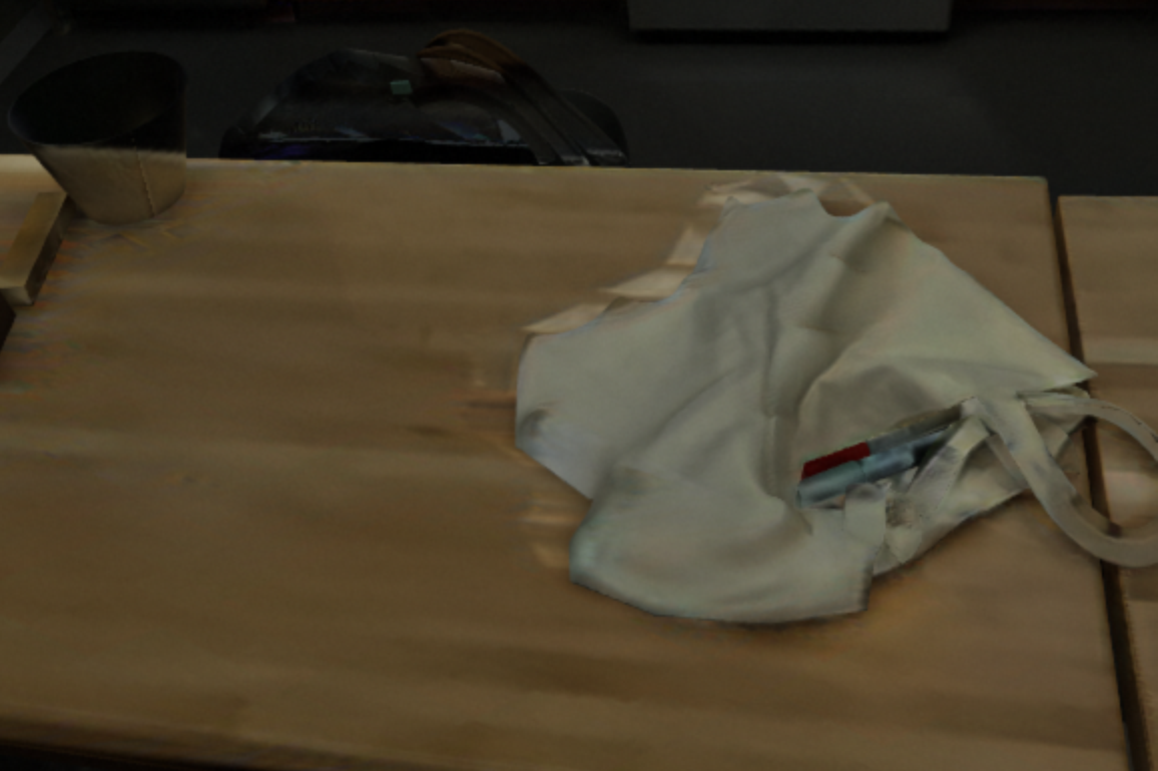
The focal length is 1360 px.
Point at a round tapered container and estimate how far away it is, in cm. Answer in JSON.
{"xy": [101, 135], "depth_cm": 129.2}
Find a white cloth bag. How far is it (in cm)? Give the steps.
Pixel: (684, 523)
Edge pixels: (517, 448), (1075, 360)
Size in the image = √((1075 - 517)² + (448 - 360)²) = 565 px
Actual size ≈ 38.3 cm
Depth = focal length × actual size / size in the image = 1360 × 38.3 / 565 = 92.2 cm
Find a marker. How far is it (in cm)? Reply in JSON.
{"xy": [898, 461], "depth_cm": 88.1}
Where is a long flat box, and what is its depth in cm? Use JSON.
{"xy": [31, 251], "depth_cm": 119.0}
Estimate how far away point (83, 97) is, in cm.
127.5
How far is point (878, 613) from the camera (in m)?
0.824
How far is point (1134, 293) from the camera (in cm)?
100.9
